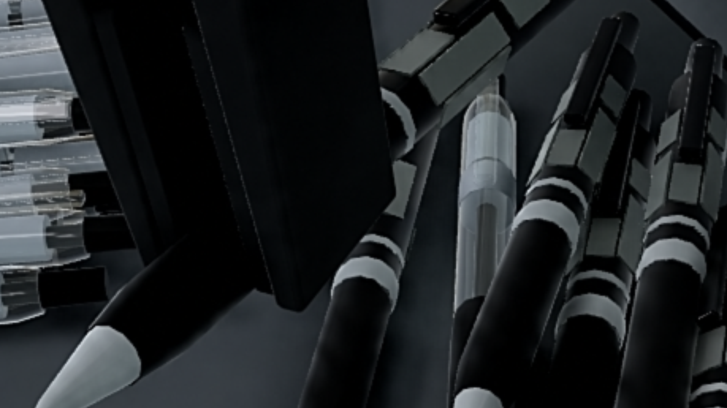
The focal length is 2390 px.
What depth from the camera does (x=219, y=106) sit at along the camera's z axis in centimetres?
27.3

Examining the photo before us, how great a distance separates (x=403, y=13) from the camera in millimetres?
520

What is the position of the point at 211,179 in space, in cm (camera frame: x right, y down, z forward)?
(-1.9, -0.3, 29.7)

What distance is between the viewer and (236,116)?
0.891 ft

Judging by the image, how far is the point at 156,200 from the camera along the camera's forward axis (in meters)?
0.29

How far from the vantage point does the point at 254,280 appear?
29.1 cm

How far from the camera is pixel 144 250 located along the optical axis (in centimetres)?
29.8

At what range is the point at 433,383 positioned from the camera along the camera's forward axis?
402mm

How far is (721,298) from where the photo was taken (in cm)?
38.5

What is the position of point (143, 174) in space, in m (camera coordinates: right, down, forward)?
(-0.027, -0.004, 0.289)
